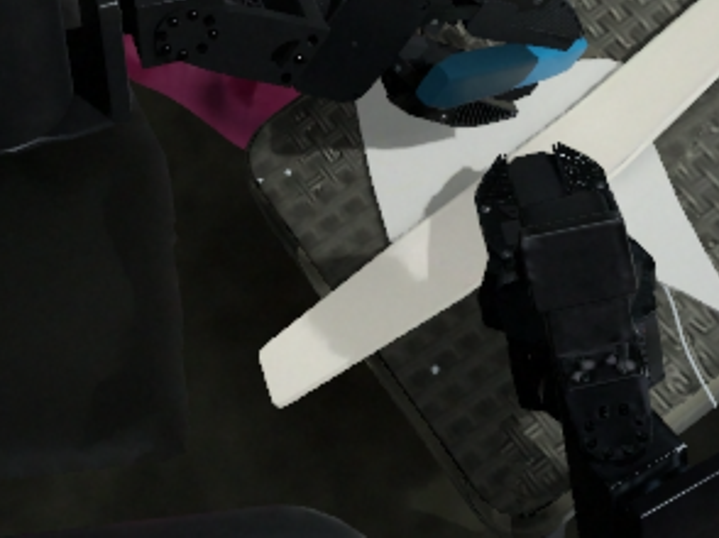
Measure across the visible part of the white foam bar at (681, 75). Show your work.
Actual size: about 4.6 cm
Edges: (652, 41), (699, 97)
Size in pixels = sqrt((699 - 652)^2 + (97 - 41)^2) = 73 px
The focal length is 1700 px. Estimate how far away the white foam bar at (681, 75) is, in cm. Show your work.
Depth = focal length * actual size / size in pixels = 1700 * 4.6 / 73 = 107.1 cm
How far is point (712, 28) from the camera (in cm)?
104.8
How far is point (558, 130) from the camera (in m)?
1.037
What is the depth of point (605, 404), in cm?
78.6
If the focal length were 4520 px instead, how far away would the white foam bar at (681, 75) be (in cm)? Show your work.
Depth = focal length * actual size / size in pixels = 4520 * 4.6 / 73 = 284.8 cm
